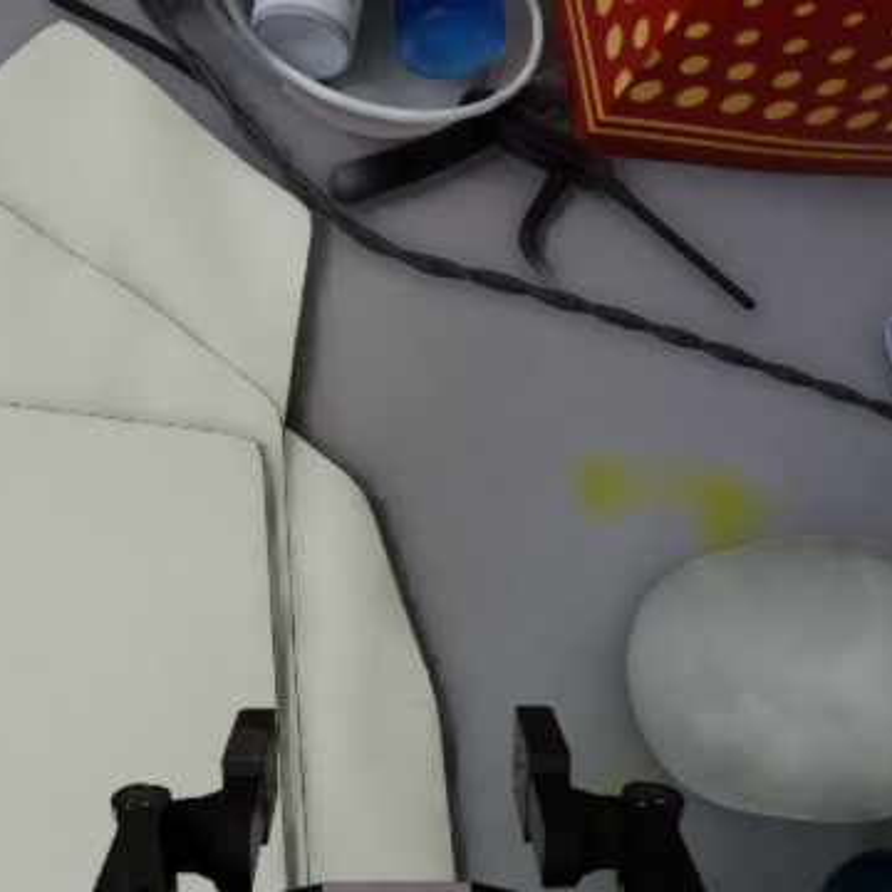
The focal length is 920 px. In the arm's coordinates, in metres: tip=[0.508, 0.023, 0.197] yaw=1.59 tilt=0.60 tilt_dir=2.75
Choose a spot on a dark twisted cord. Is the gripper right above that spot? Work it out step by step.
Dark twisted cord: pixel (154, 8)
Where the gripper would land: (297, 742)
Offset right in the picture ≈ -0.058 m
Offset up in the picture ≈ 0.246 m
Picture right, in the arm's axes = (cos(yaw), sin(yaw)) = (cos(1.59), sin(1.59)) = (-0.019, 1.000)
Picture up, in the arm's axes = (-sin(yaw), cos(yaw)) = (-1.000, -0.019)
Move = offset right × picture right + offset up × picture up = -0.058 × (-0.019, 1.000) + 0.246 × (-1.000, -0.019) = (-0.245, -0.063) m
Target = tip + move = (0.508, 0.023) + (-0.245, -0.063) = (0.263, -0.040) m
Length of the move = √((-0.245)² + (-0.063)²) = 0.253 m
Lined up (within 0.02 m)? 0.253 ≥ 0.02, so no
